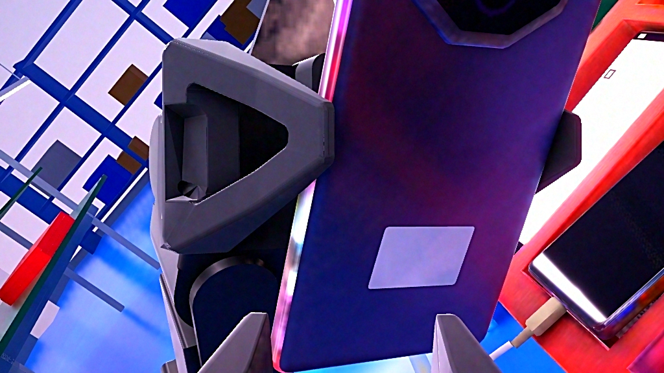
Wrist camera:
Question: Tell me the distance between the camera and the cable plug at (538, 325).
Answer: Roughly 34.5 cm from the viewpoint.

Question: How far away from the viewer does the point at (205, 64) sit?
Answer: 21.4 cm or so.

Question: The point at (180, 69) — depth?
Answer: Maybe 22.2 cm.

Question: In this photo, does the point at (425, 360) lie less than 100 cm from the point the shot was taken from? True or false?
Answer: false

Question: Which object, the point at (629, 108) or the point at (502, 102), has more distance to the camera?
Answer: I'd go with the point at (629, 108).

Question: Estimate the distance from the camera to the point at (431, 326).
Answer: It's 23.2 cm away.

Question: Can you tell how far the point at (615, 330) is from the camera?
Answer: Maybe 31.2 cm.

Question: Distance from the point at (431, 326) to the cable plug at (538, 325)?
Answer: Approximately 13.2 cm.

